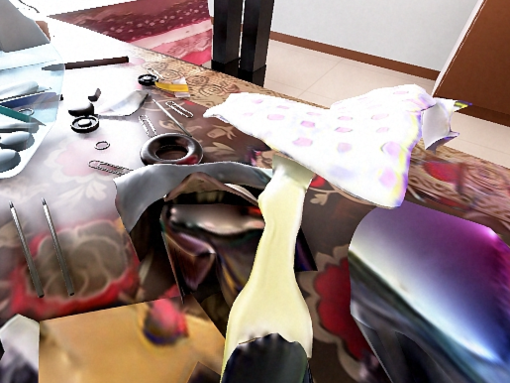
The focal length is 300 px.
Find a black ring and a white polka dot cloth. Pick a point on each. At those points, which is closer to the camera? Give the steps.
Black ring: at (193, 145), depth ~ 27.7 cm
White polka dot cloth: at (377, 164), depth ~ 15.2 cm
Compare the depths: 15.2 < 27.7
Answer: white polka dot cloth
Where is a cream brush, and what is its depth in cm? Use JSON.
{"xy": [269, 371], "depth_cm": 11.2}
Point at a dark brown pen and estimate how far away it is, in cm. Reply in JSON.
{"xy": [101, 61], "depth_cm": 42.0}
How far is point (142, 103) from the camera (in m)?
0.344
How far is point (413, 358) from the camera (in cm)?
13.5
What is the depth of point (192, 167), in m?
0.217
